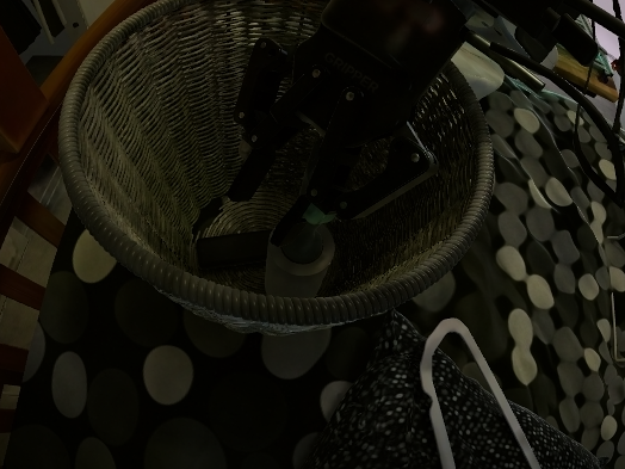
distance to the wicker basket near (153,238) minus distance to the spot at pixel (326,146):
11.0cm
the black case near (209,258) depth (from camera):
41.5cm
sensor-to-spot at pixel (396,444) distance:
28.9cm
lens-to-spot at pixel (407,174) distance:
18.7cm
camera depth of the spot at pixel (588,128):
59.5cm
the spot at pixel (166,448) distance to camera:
32.6cm
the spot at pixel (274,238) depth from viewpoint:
23.3cm
